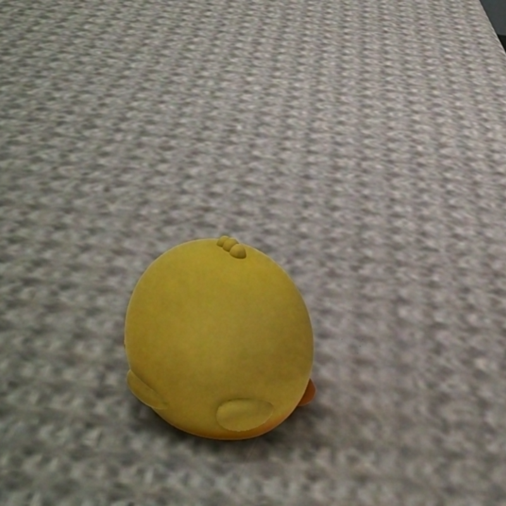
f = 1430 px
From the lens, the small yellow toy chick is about 0.245 m away.
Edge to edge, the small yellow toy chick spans 0.034 m.
